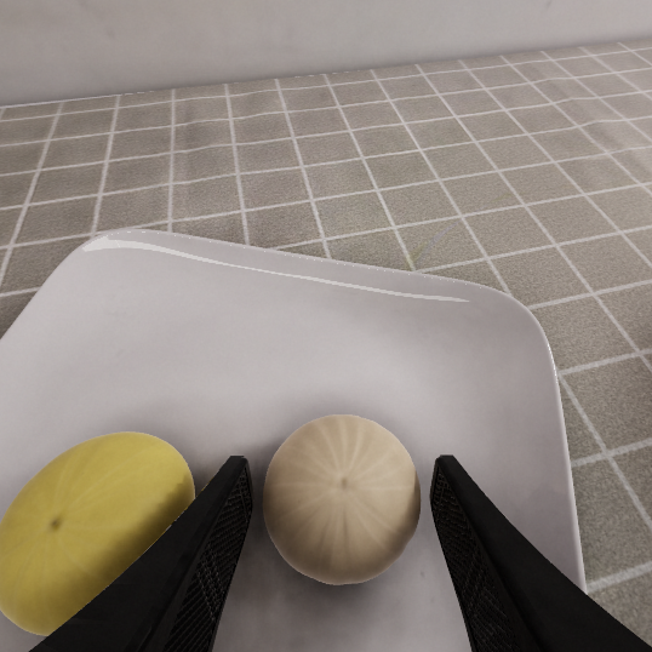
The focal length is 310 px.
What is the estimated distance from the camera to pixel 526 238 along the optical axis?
7.57 inches

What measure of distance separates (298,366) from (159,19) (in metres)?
0.322

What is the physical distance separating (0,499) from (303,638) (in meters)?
0.126

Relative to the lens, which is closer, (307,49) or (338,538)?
(338,538)

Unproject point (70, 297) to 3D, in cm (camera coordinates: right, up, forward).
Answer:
(-12.2, 1.2, 15.6)

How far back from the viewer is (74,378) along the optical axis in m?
0.147

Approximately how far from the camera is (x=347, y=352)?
0.148 m

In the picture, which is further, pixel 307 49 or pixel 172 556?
pixel 307 49

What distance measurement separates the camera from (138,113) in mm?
283

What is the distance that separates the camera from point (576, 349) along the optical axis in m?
0.151

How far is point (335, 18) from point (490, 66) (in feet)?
0.529

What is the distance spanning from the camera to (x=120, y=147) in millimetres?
258

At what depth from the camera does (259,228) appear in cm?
20.6

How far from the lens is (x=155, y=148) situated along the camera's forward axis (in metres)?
0.256

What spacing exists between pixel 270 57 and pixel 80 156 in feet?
0.624

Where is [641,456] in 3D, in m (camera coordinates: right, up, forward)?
(0.139, -0.058, 0.123)

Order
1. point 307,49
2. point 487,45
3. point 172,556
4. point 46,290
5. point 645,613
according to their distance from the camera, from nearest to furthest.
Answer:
point 172,556, point 645,613, point 46,290, point 307,49, point 487,45
